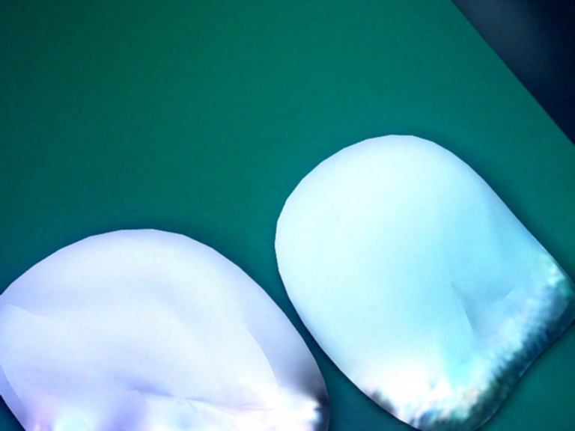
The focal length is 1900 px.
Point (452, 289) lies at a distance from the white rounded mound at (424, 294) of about 14 millimetres.
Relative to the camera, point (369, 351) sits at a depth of 896 millimetres.
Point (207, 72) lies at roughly 996 millimetres from the camera.
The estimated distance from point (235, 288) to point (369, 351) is 72 millimetres.
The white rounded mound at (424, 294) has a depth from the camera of 901 millimetres.
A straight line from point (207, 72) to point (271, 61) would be 34 millimetres long.
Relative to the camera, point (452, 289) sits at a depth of 902 millimetres.
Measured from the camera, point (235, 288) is 913 millimetres away.
